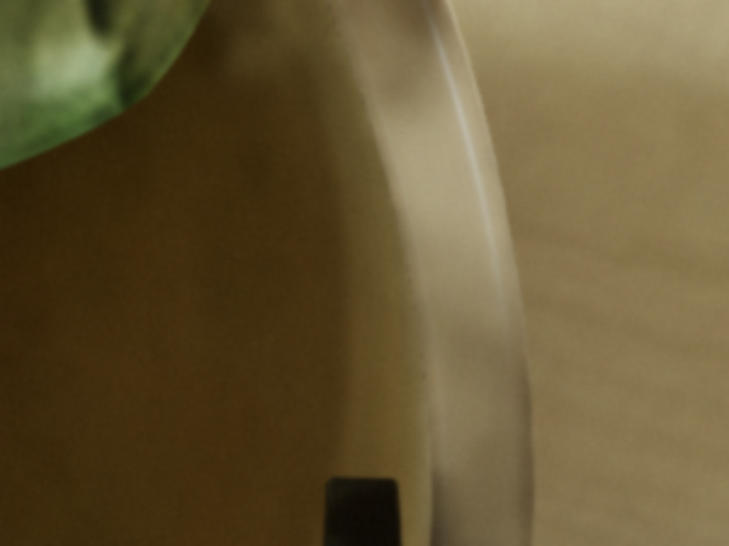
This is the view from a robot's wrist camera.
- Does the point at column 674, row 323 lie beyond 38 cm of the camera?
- nope
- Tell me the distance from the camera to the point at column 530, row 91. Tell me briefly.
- 27 cm, roughly.
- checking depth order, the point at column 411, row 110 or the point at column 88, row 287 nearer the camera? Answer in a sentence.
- The point at column 411, row 110 is nearer the lens.
